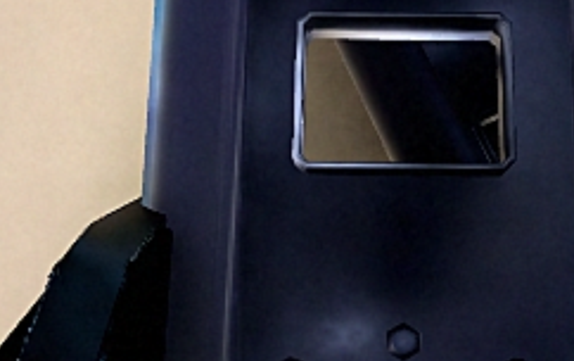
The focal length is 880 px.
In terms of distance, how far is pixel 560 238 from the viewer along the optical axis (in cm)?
10.5

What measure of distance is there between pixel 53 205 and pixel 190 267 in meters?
0.089

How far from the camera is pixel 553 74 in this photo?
109 millimetres

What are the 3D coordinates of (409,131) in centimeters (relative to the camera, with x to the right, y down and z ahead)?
(2.2, -0.9, 15.4)

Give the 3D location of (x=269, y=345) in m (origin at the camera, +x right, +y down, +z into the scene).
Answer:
(-0.002, 0.019, 0.105)

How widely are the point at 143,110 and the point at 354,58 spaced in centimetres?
4.5

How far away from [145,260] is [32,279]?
0.091m

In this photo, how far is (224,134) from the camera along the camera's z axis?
0.096m

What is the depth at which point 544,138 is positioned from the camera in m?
0.108

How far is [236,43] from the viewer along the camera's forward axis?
0.097 m

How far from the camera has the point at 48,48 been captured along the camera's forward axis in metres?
0.185

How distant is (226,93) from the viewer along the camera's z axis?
0.316 feet

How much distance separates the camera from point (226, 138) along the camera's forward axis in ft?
0.312

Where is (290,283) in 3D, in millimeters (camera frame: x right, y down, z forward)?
(1, 12, 107)

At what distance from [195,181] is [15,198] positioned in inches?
3.61

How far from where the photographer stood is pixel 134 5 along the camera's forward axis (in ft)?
0.607
